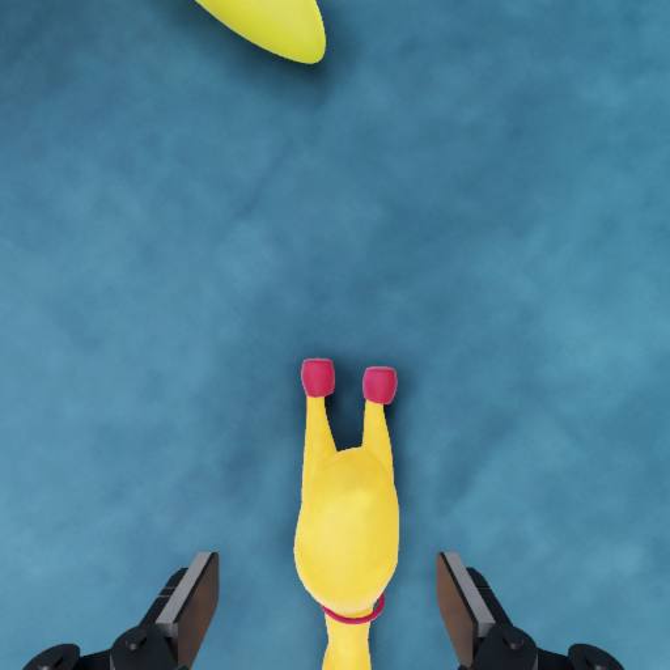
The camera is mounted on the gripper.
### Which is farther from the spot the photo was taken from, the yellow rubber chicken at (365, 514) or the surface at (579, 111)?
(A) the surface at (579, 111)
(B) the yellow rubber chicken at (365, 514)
A

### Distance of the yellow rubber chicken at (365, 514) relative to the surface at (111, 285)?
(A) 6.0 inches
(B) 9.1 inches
A

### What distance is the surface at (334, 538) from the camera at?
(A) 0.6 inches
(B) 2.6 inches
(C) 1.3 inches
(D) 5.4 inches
D

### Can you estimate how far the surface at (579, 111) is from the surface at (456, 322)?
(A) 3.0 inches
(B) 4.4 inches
B

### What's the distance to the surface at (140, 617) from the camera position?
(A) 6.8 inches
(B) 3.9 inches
A

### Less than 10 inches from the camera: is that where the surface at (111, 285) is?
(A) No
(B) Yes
B

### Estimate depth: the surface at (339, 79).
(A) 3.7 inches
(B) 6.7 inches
B

